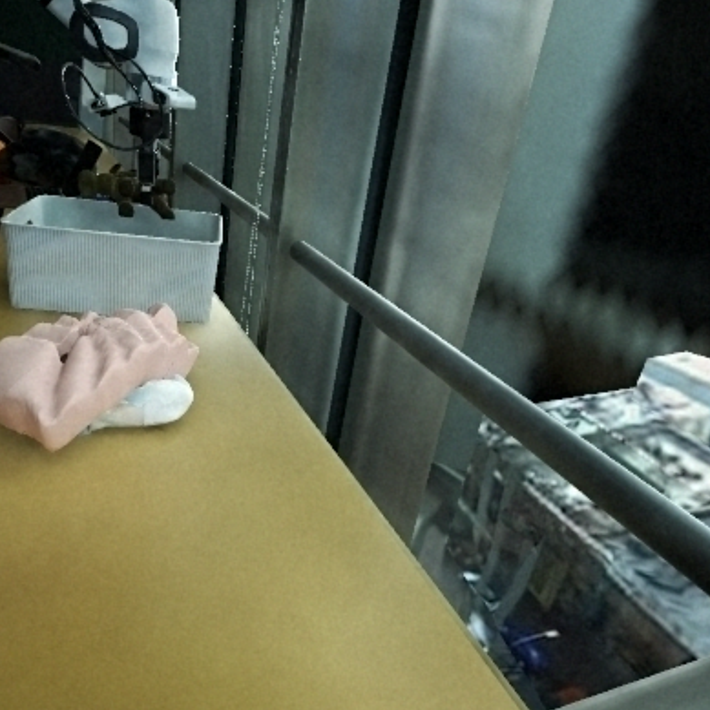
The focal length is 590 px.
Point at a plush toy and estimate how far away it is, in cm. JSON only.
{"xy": [121, 188], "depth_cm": 106.0}
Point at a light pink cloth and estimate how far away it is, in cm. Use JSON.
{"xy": [41, 395], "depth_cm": 63.9}
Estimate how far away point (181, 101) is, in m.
1.039
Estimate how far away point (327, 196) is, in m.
1.063
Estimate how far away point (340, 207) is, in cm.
108.2
